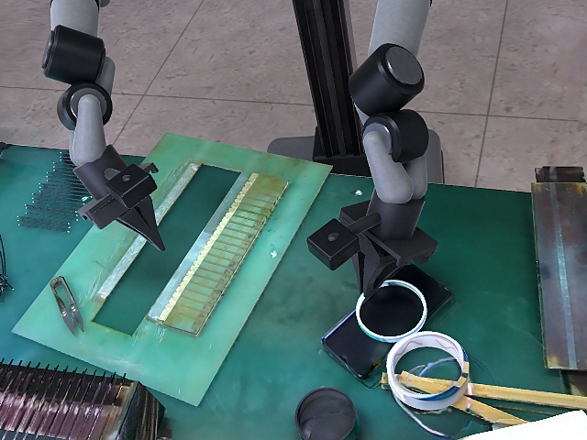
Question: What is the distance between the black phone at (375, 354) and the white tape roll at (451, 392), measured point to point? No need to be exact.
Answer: approximately 0.10 metres

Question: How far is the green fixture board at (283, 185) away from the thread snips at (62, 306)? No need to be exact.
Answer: approximately 0.34 metres

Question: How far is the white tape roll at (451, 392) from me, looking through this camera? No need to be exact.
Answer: approximately 0.70 metres

